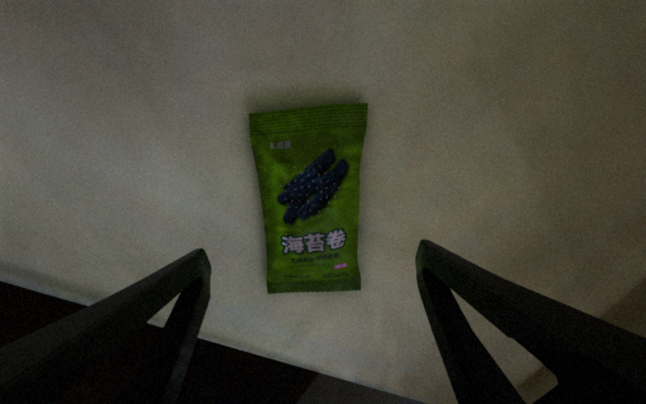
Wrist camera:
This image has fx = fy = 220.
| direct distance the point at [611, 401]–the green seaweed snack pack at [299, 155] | 13.7 centimeters |
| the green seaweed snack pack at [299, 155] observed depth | 13.9 centimeters |
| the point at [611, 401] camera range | 3.6 centimeters |
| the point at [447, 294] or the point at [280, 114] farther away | the point at [280, 114] |
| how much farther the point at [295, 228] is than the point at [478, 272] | 8.3 centimeters |
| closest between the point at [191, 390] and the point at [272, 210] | the point at [272, 210] |
